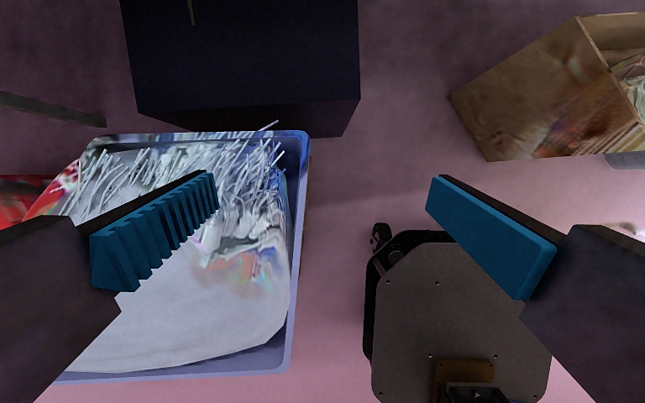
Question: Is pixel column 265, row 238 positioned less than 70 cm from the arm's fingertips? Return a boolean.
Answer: true

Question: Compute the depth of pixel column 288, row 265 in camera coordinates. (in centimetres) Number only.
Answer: 47.6

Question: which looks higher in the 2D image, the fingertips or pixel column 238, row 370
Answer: the fingertips

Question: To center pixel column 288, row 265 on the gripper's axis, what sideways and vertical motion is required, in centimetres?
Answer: 7.8 to the left and 29.6 down

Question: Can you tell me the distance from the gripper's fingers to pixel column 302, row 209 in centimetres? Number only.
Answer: 37.7

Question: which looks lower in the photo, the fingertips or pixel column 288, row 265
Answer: pixel column 288, row 265

